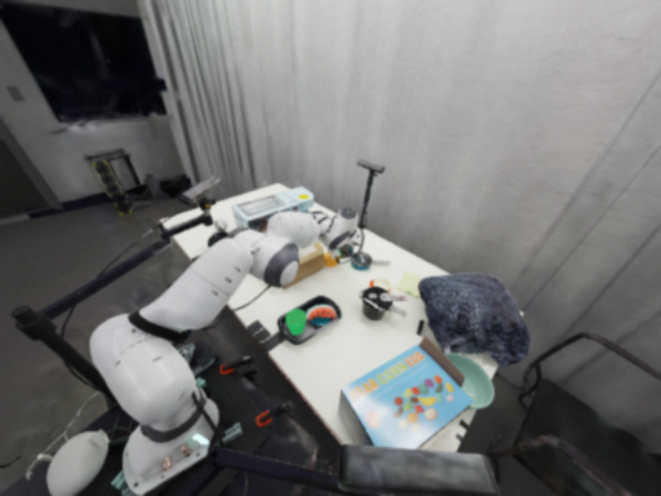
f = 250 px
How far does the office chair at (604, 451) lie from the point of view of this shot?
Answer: 102.7 centimetres
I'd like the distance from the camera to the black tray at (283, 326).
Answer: 97.4 centimetres
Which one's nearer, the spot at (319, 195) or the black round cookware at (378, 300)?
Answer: The black round cookware at (378, 300)
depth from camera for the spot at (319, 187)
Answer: 213.3 centimetres
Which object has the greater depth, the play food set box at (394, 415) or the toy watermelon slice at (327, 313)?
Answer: The toy watermelon slice
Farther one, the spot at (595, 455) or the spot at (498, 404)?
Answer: The spot at (498, 404)
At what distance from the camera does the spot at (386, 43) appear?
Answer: 127.1 centimetres
